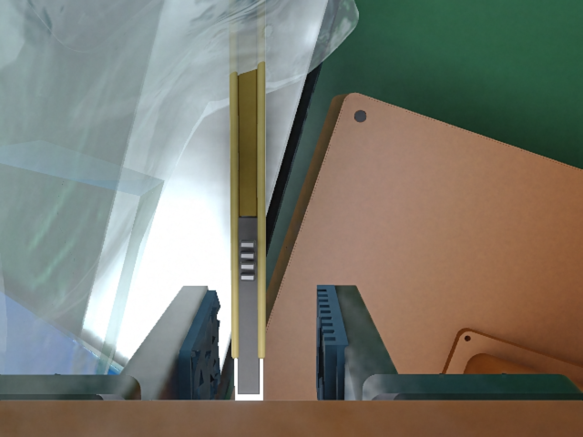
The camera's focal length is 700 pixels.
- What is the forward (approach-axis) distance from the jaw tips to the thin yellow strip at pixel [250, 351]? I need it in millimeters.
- ~55 millimeters
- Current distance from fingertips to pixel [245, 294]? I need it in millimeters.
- ~56 millimeters
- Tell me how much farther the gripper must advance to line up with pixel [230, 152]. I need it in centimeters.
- ~5.5 centimeters
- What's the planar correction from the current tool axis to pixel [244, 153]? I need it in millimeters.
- 9 millimeters to the left, then 38 millimeters up
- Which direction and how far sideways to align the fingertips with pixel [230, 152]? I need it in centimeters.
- 1.3 centimeters to the left
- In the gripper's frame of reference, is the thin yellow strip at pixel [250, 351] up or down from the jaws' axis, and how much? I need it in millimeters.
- 24 millimeters down
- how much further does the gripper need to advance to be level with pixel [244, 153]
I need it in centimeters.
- ~5.6 centimeters
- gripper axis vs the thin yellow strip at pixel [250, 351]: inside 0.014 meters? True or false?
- false
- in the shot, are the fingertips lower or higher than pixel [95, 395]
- higher
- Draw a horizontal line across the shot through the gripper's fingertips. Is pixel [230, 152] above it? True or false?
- true
